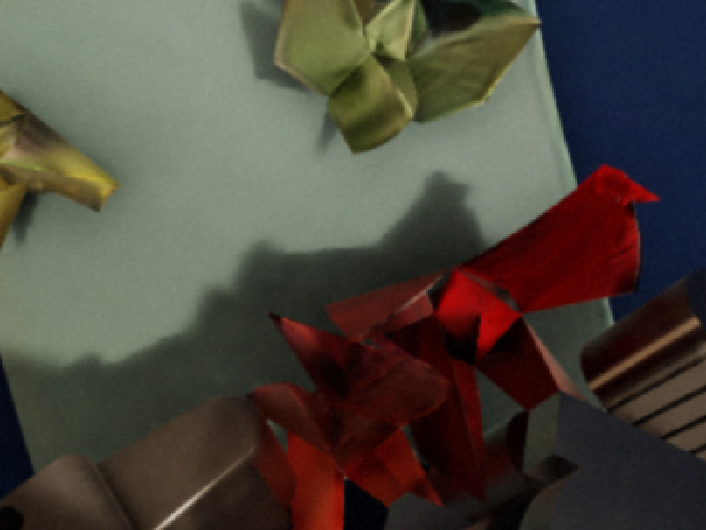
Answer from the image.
### Depth estimate for the surface at (x=121, y=84), please. A rough figure will do.
18 centimeters

### How far into the scene is the surface at (x=16, y=48), counting from the camera? A rough figure will do.
18 centimeters

### Which is closer to where the photo was taken from, the surface at (x=116, y=471) or the surface at (x=584, y=327)?
the surface at (x=116, y=471)

